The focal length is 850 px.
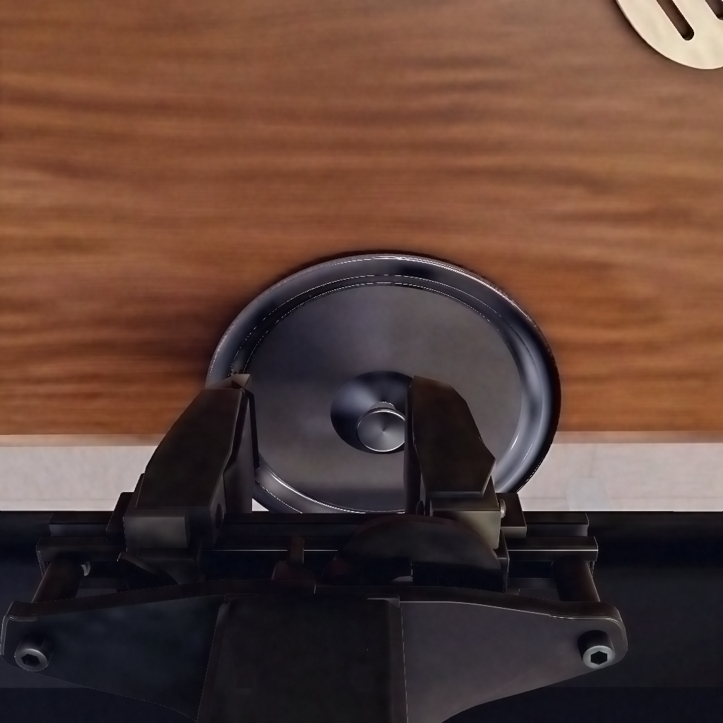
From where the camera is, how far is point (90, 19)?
184 millimetres

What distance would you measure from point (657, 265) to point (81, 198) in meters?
0.14

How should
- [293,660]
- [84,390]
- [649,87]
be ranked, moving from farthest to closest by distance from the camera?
[84,390] > [649,87] > [293,660]

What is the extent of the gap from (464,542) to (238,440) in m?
0.05

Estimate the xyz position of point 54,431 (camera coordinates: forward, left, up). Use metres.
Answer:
(0.246, 0.088, -0.020)

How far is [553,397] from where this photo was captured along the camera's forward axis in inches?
9.16

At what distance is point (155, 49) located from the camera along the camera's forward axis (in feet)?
0.61

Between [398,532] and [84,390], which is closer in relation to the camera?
[398,532]

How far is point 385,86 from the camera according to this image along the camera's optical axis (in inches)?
7.53

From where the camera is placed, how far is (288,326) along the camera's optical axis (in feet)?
0.74

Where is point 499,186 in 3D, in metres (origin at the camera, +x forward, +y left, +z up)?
(0.204, -0.033, 0.042)

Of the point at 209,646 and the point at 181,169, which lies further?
the point at 181,169

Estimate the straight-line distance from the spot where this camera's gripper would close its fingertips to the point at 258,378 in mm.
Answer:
46

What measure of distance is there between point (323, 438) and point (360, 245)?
60 millimetres

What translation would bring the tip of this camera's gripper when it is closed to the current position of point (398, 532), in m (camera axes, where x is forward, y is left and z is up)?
(-0.056, -0.013, -0.013)

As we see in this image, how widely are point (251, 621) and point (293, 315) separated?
0.356 ft

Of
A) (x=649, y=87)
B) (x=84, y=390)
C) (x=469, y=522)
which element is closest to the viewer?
(x=469, y=522)

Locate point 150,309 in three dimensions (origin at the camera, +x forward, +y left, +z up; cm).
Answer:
(22.3, 5.5, 1.4)

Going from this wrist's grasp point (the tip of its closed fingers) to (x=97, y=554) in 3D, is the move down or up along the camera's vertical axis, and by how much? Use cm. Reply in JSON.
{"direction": "down", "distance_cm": 2.0}

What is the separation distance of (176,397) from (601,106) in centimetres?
13.4

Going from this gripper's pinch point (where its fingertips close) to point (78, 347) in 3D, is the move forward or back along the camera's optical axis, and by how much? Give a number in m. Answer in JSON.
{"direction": "forward", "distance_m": 0.035}

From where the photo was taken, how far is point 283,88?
0.19 meters

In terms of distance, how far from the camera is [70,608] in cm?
13.5

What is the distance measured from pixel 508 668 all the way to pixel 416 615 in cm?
1.9

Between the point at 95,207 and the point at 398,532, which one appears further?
the point at 95,207

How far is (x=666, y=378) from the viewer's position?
234 mm

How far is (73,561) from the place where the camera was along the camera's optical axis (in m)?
0.15
